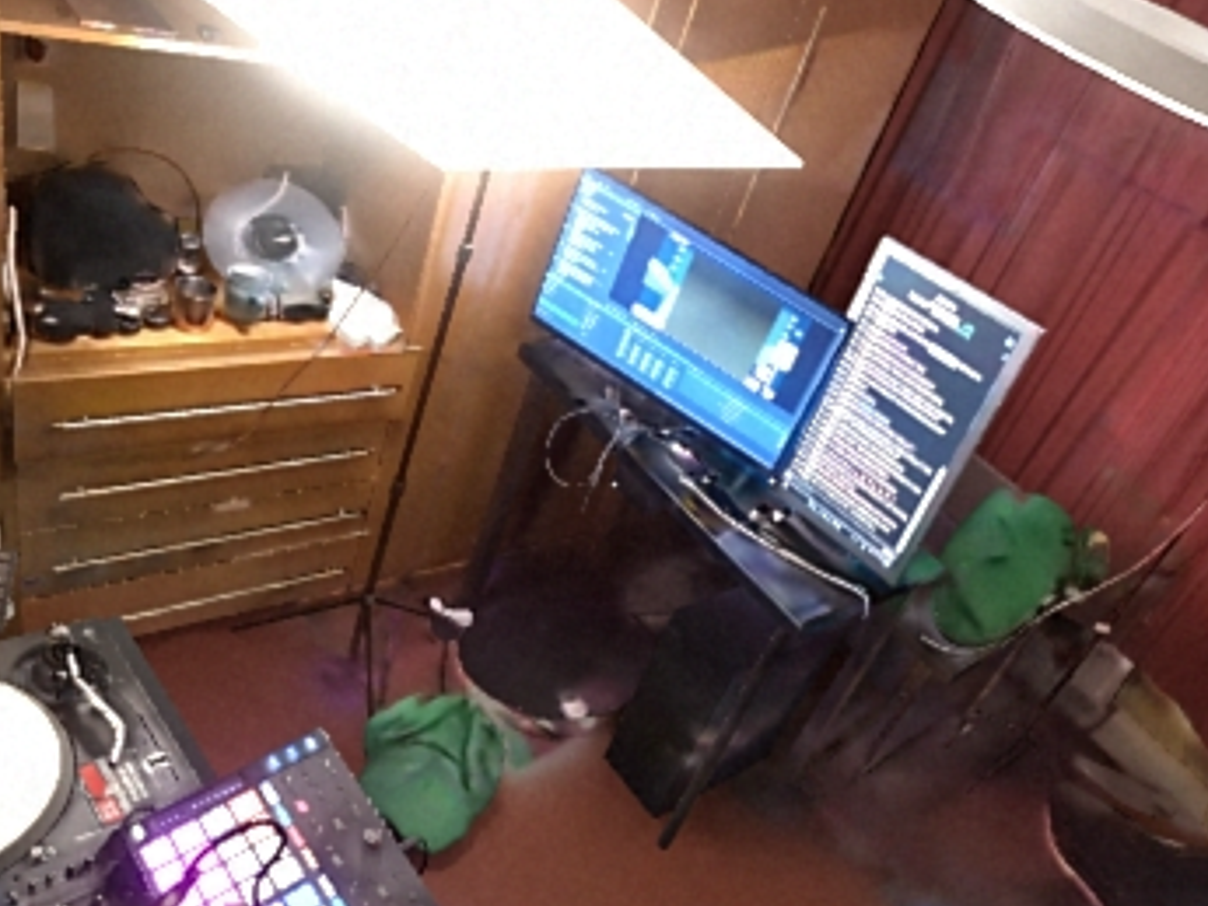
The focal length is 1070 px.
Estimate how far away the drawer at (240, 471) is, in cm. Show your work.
Real size ≈ 75.6 cm
Edges: (18, 497), (378, 455)
Apparent size = √((378 - 18)² + (497 - 455)²) = 362 px
Depth = focal length · real size / apparent size = 1070 · 75.6 / 362 = 223.5 cm
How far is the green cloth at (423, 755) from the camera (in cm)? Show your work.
Real size ≈ 33.7 cm
Edges: (381, 713), (482, 814)
Apparent size = √((482 - 381)² + (814 - 713)²) = 143 px
Depth = focal length · real size / apparent size = 1070 · 33.7 / 143 = 252.2 cm
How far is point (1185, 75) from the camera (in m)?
0.894
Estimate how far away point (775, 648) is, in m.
2.242
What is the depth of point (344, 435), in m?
2.533
